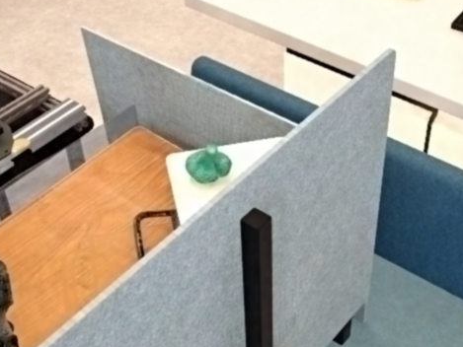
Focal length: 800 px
1. Would you mind estimating how wide the green broccoli is?
2.0 inches
2. Find the depth of the green broccoli.
37.0 inches
